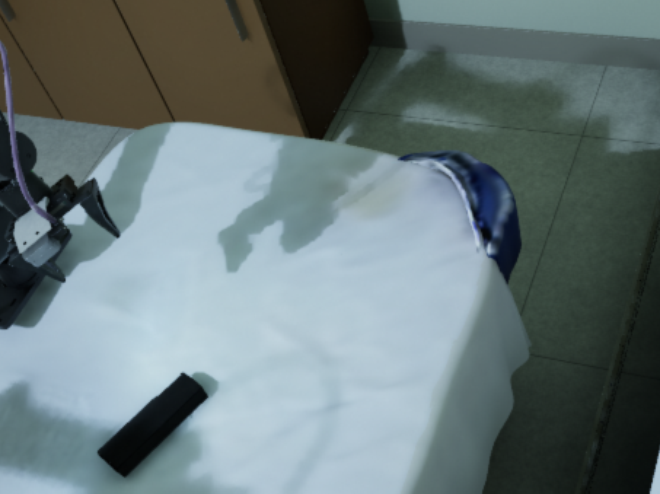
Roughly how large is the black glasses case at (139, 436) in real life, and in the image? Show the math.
True span ≈ 16.1 cm
Opposite edges: (109, 466), (196, 382)
Span in the image = √((196 − 109)² + (466 − 382)²) = 121 px
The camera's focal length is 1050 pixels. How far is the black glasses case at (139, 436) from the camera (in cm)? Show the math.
Depth = focal length × true span / span in the image = 1050 × 16.1 / 121 = 139.7 cm
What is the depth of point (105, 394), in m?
1.538
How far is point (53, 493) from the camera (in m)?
1.445
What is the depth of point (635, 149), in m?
2.335
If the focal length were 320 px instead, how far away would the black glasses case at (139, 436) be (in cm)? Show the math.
Depth = focal length × true span / span in the image = 320 × 16.1 / 121 = 42.6 cm
